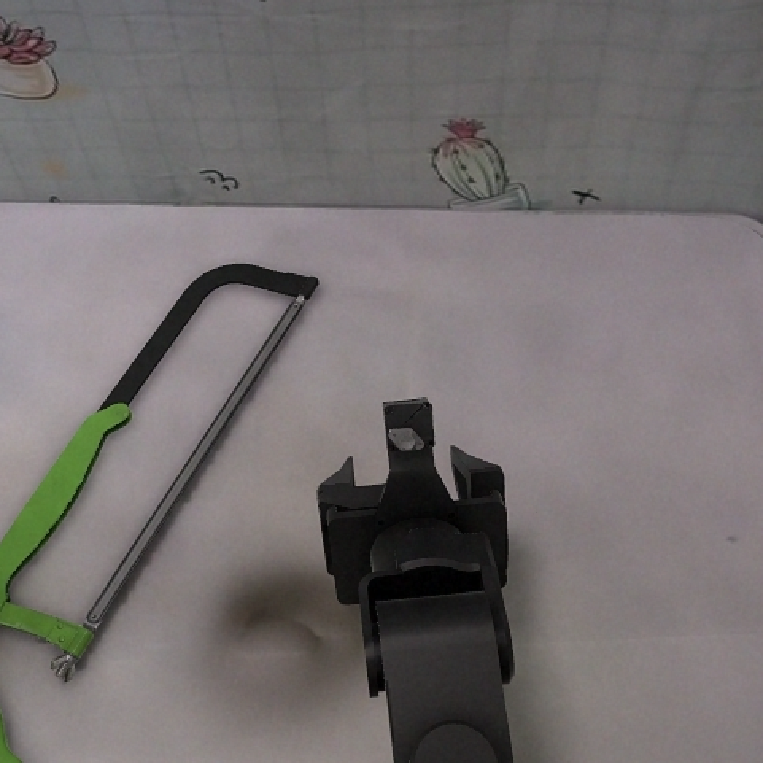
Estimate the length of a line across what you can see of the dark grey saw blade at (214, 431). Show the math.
Actual size ≈ 30.0 cm
Endpoints: (90, 623), (299, 302)
Size in pixels = √((299 - 90)² + (623 - 302)²) = 383 px
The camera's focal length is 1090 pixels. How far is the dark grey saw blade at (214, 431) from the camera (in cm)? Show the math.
Distance from the camera = focal length × actual size / size in pixels = 1090 × 30.0 / 383 = 85.4 cm
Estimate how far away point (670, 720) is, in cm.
68.9
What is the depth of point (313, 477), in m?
0.804
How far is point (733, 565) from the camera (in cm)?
73.9
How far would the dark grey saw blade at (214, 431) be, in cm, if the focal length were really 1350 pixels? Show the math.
Distance from the camera = focal length × actual size / size in pixels = 1350 × 30.0 / 383 = 105.7 cm
